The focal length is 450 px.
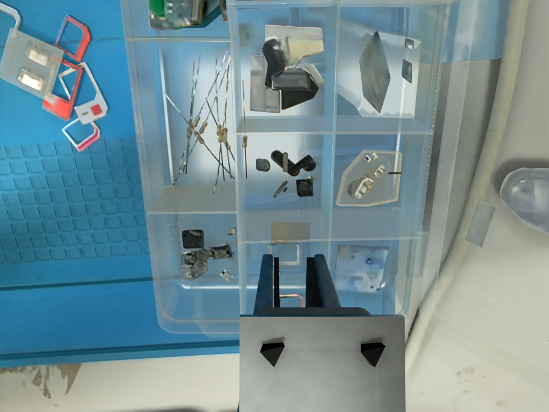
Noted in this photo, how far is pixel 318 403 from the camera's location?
0.074 m

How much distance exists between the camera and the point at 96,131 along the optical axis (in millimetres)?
214

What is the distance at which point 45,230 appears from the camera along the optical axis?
237 mm

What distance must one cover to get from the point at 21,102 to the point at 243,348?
191mm

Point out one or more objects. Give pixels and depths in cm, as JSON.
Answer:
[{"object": "dark grey rounded block", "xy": [303, 88], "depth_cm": 19.1}, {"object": "resistors", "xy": [224, 131], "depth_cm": 18.6}]

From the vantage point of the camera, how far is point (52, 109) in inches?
8.23

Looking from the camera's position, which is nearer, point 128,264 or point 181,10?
point 181,10

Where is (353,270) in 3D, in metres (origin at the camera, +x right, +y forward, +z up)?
(0.039, 0.226, -0.032)

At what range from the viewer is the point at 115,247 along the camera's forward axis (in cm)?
24.0

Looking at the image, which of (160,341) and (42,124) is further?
(160,341)

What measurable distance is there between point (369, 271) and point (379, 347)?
6.22 inches

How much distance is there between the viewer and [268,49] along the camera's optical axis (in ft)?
0.605

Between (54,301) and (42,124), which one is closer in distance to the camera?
(42,124)

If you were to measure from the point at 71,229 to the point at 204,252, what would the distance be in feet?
0.245

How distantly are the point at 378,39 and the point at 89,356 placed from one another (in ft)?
0.744

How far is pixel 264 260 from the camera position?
18.1cm

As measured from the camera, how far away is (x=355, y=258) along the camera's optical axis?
224 mm

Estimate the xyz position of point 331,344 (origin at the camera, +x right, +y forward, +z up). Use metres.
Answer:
(0.009, 0.074, -0.023)
